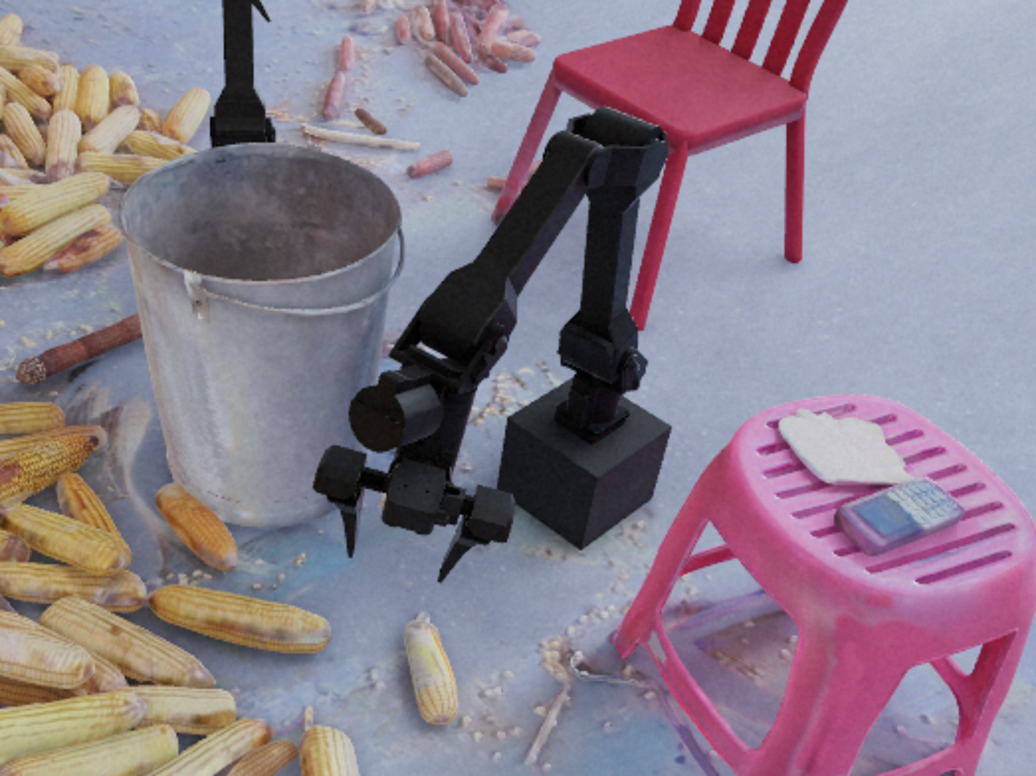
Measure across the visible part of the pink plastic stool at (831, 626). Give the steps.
Actual size ≈ 34.9 cm
Edge pixels: (661, 540), (998, 712)
Apparent size = √((998 - 661)² + (712 - 540)²) = 378 px
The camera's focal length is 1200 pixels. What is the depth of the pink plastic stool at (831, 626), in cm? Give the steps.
Depth = focal length × actual size / apparent size = 1200 × 34.9 / 378 = 110.8 cm
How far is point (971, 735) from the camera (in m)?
1.148
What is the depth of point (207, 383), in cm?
129.5
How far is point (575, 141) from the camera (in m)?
1.051
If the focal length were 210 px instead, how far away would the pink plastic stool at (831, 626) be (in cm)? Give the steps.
Depth = focal length × actual size / apparent size = 210 × 34.9 / 378 = 19.4 cm
